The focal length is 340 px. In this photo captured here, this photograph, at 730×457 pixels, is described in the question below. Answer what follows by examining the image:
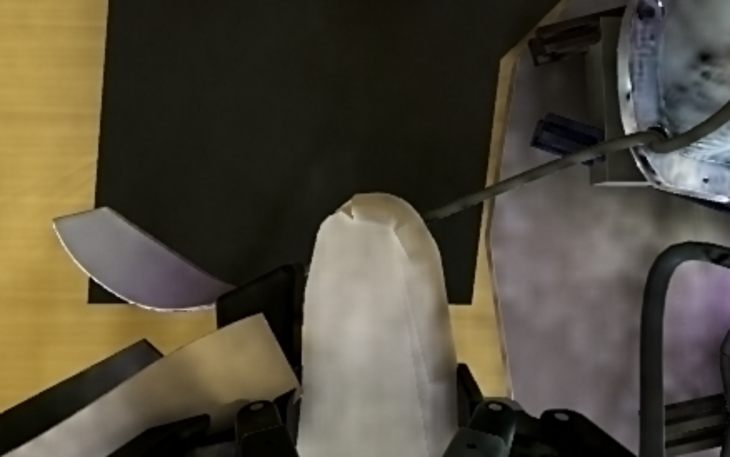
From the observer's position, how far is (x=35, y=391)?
0.283 metres

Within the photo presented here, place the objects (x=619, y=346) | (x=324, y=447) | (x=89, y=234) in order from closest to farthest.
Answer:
1. (x=324, y=447)
2. (x=89, y=234)
3. (x=619, y=346)

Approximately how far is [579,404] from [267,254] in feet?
0.814

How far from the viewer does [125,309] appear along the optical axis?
0.277 meters

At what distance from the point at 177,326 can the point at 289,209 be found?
11.8cm

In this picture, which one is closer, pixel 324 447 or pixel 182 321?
pixel 324 447

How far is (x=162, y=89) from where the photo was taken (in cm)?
27.4

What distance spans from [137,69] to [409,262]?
27.6 centimetres

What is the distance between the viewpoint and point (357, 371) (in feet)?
0.448

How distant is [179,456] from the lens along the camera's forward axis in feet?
0.351

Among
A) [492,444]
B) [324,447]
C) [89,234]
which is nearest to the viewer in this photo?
[492,444]

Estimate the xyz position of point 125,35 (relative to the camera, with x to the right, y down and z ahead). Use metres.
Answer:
(-0.185, -0.153, 0.277)

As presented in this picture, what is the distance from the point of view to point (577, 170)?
23.2 cm

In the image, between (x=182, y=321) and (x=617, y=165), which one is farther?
(x=182, y=321)

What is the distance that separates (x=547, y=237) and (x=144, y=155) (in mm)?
309

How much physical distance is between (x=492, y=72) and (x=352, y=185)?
0.142 meters

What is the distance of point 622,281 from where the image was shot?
22.9 centimetres

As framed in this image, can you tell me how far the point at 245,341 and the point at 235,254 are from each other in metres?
0.149

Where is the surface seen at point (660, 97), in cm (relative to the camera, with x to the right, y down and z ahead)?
(17.7, -7.8, 17.9)

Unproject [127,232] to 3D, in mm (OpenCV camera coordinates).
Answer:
(-107, 1, 169)

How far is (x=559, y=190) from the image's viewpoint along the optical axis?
23.3 cm

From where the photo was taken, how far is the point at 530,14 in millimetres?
246
